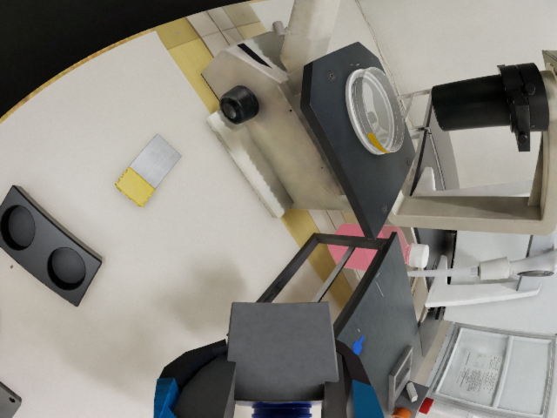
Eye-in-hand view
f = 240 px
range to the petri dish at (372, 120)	20.5 cm.
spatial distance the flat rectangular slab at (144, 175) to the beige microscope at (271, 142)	16.8 cm.
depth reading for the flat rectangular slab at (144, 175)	26.0 cm.
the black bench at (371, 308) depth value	29.0 cm.
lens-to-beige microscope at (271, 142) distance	31.7 cm.
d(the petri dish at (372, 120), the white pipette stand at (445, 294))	45.7 cm.
